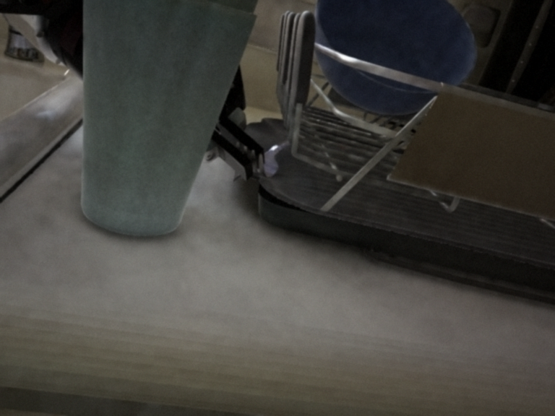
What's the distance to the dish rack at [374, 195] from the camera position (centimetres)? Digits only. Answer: 42.4
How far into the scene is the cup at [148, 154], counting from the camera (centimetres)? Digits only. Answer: 26.7
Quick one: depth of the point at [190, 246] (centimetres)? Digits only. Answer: 29.7
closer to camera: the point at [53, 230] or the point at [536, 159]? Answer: point at [53, 230]
